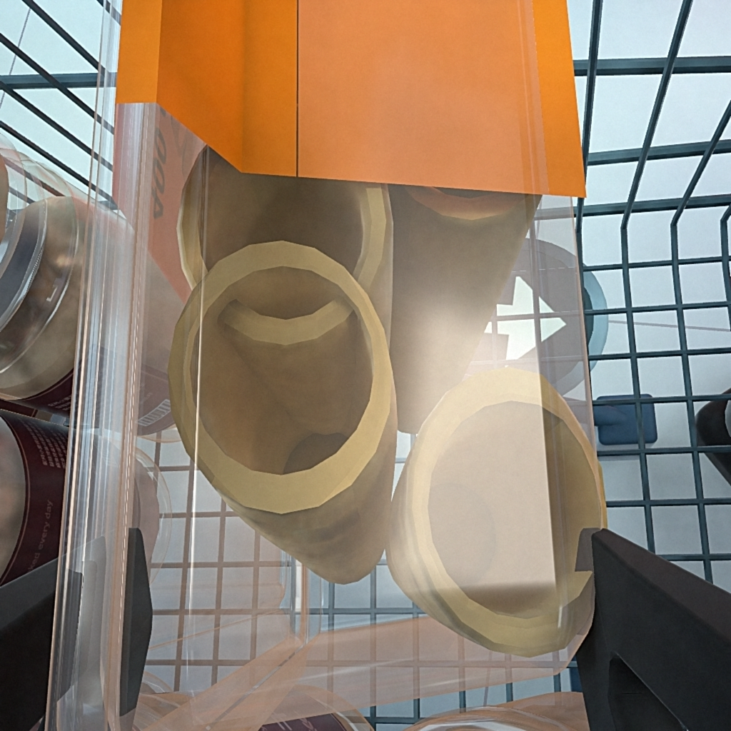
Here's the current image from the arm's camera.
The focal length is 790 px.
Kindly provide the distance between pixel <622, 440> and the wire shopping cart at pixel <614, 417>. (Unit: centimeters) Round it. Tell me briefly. approx 2 cm
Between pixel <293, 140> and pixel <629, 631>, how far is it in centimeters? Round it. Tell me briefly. They're about 6 cm apart.
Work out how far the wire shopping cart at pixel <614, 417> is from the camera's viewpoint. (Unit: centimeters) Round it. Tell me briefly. Looks like 70 cm.
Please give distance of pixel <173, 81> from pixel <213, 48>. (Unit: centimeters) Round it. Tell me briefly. The distance is about 1 cm.
